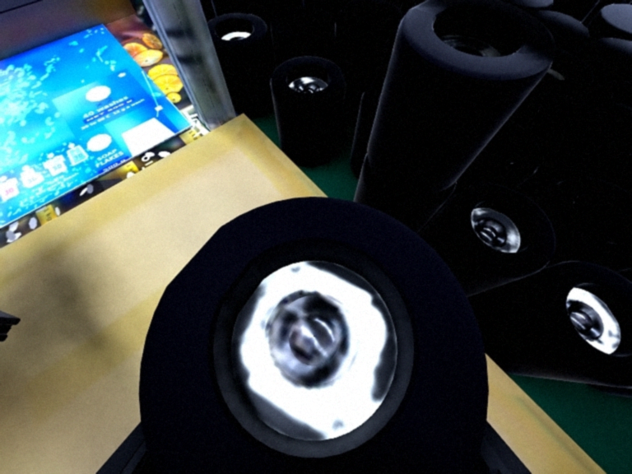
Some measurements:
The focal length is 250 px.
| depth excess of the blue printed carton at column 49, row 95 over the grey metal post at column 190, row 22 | 0.125 m |
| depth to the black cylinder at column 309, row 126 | 0.295 m |
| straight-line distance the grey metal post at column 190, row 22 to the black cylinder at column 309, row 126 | 0.154 m |
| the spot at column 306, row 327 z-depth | 0.077 m |
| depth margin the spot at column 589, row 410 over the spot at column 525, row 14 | 0.094 m |
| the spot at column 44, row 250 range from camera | 0.278 m |
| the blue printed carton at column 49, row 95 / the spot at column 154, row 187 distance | 0.261 m |
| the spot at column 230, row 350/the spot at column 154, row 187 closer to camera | The spot at column 230, row 350 |
